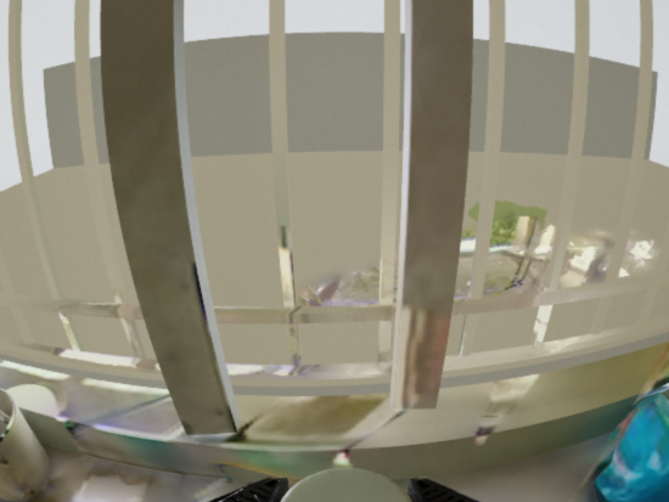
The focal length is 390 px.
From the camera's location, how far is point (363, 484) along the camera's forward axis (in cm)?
9.0

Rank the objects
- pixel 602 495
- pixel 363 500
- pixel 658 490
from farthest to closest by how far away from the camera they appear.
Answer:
pixel 602 495 → pixel 658 490 → pixel 363 500

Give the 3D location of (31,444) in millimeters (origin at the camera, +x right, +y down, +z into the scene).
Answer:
(-300, 198, 268)

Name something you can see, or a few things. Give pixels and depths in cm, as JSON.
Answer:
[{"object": "white mug", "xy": [6, 460], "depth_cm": 22.9}, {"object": "blue package", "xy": [645, 446], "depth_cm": 23.5}]

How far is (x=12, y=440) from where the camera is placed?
240 millimetres

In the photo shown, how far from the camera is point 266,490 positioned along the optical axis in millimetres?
91

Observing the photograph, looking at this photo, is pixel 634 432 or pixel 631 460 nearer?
pixel 631 460

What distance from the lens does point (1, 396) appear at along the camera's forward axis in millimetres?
280

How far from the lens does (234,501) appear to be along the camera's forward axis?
8.4 cm

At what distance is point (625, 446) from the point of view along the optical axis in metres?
0.250

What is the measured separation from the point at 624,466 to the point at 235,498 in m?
0.339

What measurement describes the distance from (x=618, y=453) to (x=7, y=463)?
551 mm

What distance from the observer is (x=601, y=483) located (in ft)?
0.816

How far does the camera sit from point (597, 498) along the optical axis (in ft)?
0.809

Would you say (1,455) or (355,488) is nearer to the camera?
(355,488)

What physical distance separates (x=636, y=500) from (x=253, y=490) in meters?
0.340

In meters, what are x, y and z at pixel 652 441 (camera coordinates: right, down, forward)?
(0.280, 0.182, 0.236)
